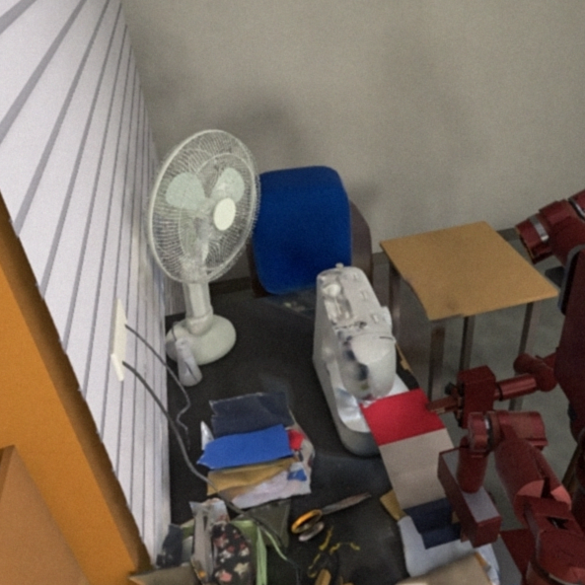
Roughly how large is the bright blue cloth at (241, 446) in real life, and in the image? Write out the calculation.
Actual size ≈ 17.4 cm
Opposite edges: (204, 452), (289, 440)
Size in pixels = √((289 − 204)² + (452 − 440)²) = 86 px
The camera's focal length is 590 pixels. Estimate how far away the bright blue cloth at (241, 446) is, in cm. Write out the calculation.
Depth = focal length × actual size ÷ size in pixels = 590 × 17.4 ÷ 86 = 119.4 cm
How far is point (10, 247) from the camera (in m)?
0.676
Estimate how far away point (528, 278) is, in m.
1.886
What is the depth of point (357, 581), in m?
1.112
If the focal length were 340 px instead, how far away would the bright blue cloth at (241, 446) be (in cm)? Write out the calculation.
Depth = focal length × actual size ÷ size in pixels = 340 × 17.4 ÷ 86 = 68.8 cm
